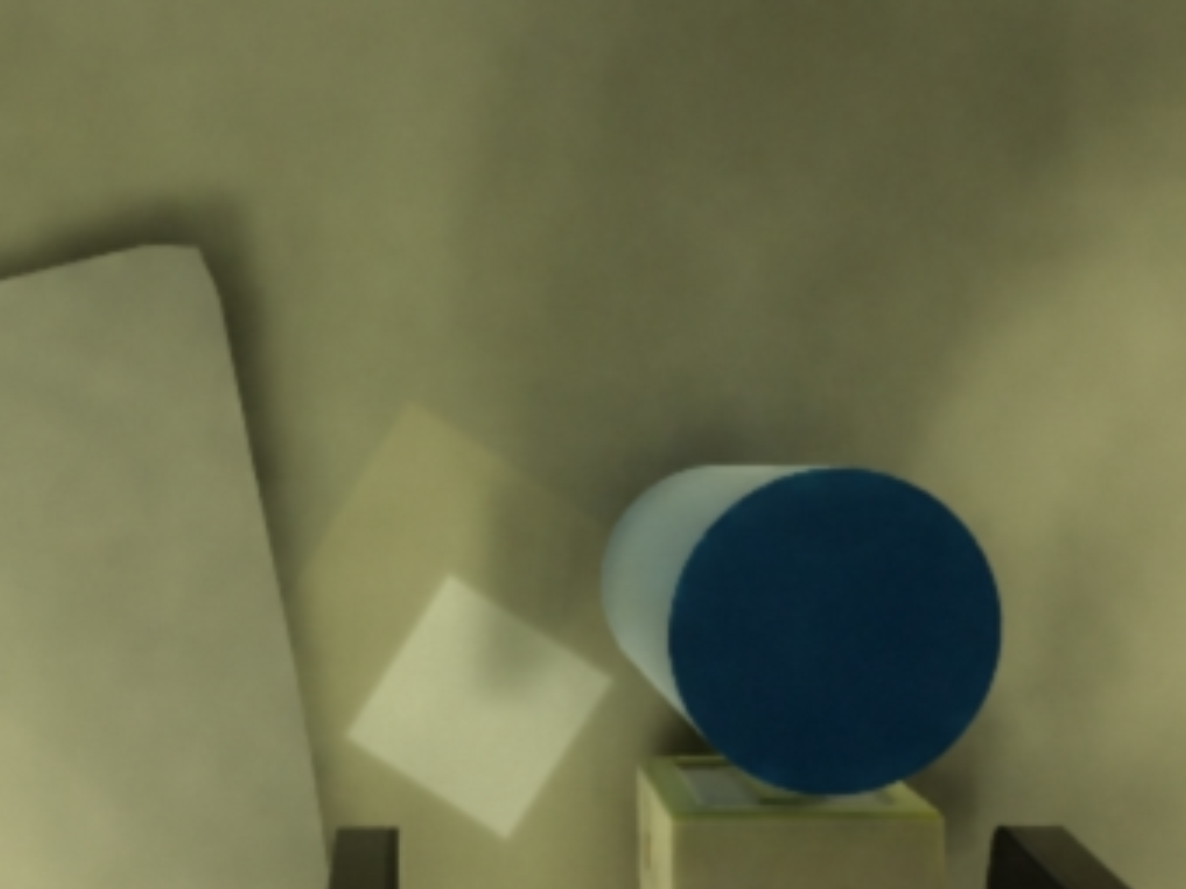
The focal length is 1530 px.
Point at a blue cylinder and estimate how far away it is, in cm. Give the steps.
Position in the image: (806, 565)
Endpoints: (801, 465), (801, 793)
Size in the image = 793 - 465 = 328 px
Physical size ≈ 2.9 cm
Distance from the camera = focal length × physical size / size in the image = 1530 × 2.9 / 328 = 13.5 cm
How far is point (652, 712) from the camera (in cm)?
19.3
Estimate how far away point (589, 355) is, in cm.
18.8
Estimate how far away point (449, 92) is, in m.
0.185
